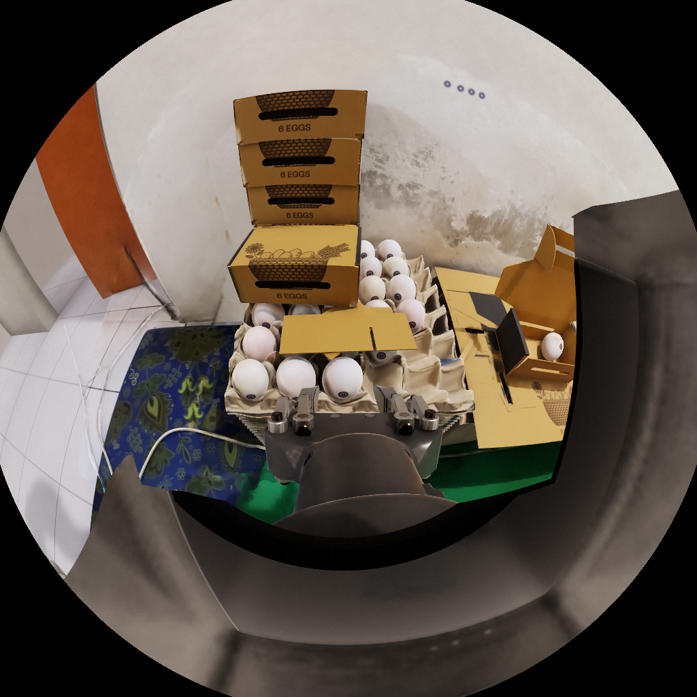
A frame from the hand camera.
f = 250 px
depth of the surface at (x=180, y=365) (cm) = 50.9
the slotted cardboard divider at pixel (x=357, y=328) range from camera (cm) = 27.6
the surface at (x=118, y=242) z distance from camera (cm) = 55.1
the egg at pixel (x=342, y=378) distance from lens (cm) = 25.0
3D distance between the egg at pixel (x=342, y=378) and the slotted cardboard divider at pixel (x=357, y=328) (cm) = 6.0
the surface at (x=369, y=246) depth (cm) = 40.0
